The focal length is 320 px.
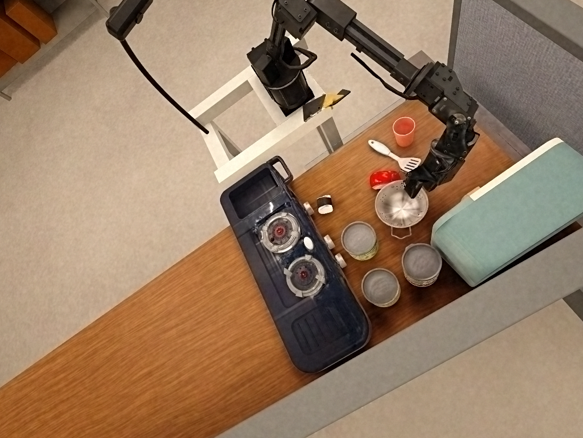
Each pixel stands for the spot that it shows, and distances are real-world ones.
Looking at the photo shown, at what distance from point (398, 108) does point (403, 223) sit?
27.2 centimetres

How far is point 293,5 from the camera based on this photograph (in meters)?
0.426

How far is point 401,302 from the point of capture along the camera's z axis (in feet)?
1.887

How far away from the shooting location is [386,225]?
630 millimetres

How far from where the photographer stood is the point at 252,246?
673mm

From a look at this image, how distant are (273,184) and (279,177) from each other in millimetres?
45

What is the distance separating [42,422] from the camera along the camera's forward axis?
782 millimetres

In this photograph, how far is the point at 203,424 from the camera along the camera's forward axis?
63.5cm

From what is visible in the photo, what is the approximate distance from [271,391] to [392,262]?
0.342m

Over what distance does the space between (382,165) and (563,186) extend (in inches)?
12.52

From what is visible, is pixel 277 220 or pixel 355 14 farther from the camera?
pixel 277 220

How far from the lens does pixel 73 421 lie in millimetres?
751

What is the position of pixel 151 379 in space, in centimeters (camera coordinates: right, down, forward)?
(-31.4, 36.1, 71.1)

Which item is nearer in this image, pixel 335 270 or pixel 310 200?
pixel 335 270

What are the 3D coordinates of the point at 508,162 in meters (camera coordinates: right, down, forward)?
(0.405, -0.105, 0.586)

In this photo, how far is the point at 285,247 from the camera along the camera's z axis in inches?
25.18

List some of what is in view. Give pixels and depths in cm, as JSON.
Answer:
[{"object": "dark blue stove", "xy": [277, 230], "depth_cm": 65.8}, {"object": "pink cup", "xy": [401, 128], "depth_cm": 66.5}, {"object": "silver bowl", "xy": [408, 210], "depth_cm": 61.6}]

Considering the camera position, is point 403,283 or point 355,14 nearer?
point 355,14
